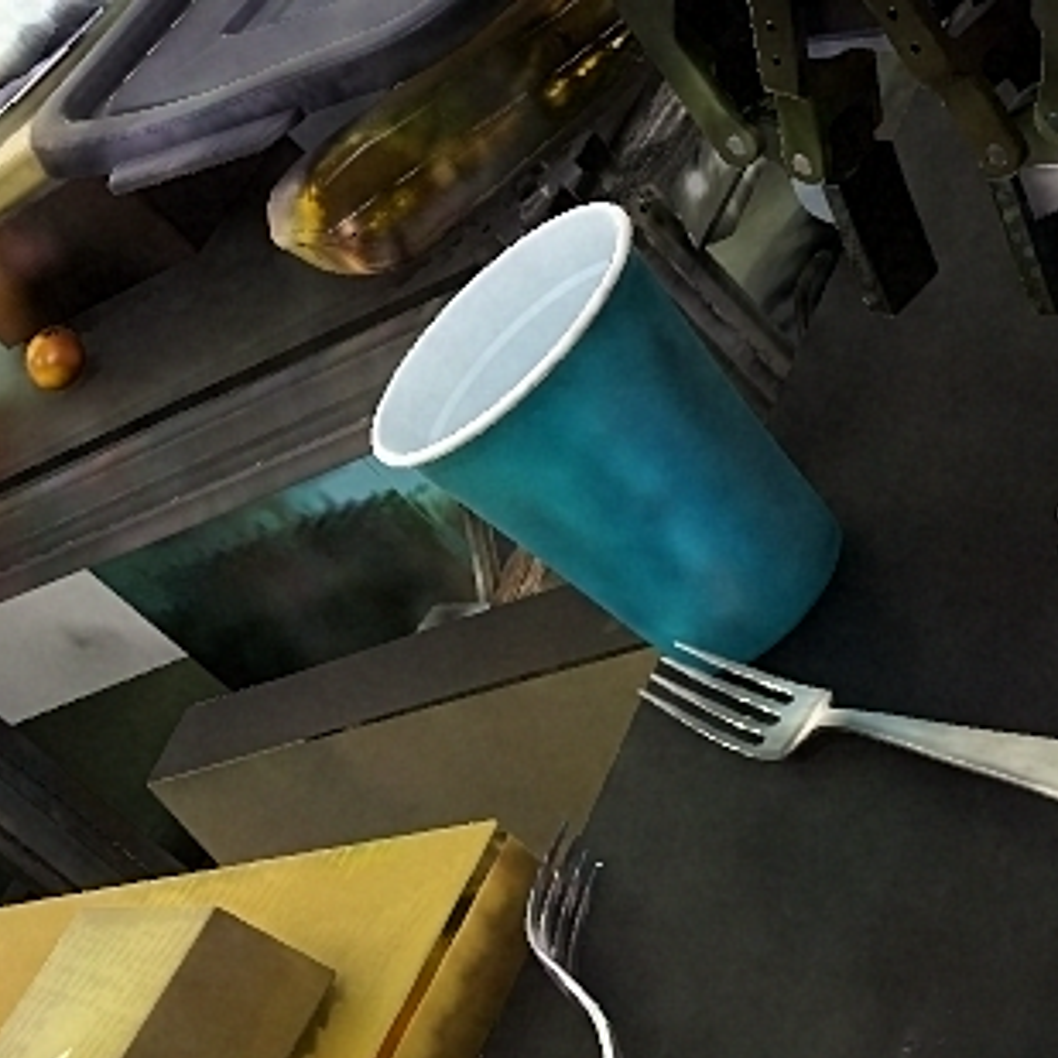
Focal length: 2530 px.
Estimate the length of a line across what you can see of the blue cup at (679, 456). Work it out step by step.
Real size ≈ 13.6 cm
Opposite edges: (452, 301), (834, 562)
Size in pixels = √((834 - 452)² + (562 - 301)²) = 463 px
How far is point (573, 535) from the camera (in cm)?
69.4
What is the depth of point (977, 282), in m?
0.785
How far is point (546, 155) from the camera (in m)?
0.911
